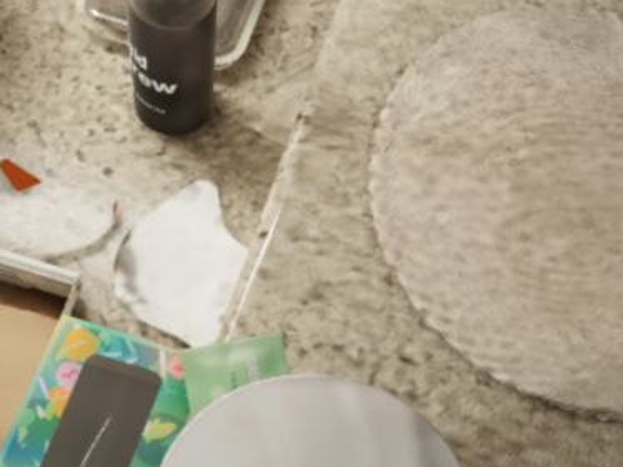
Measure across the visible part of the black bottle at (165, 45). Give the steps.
Real size ~ 6.8 cm
Edge pixels: (129, 45), (214, 45)
Size in pixels = 214 - 129 = 85 px
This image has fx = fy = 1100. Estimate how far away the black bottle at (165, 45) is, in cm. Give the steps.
Depth = focal length * real size / size in pixels = 1100 * 6.8 / 85 = 88.0 cm
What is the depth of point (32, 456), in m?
0.77
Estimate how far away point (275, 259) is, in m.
0.84
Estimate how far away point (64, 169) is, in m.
0.96
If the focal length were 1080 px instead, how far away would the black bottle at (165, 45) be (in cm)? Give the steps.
Depth = focal length * real size / size in pixels = 1080 * 6.8 / 85 = 86.4 cm
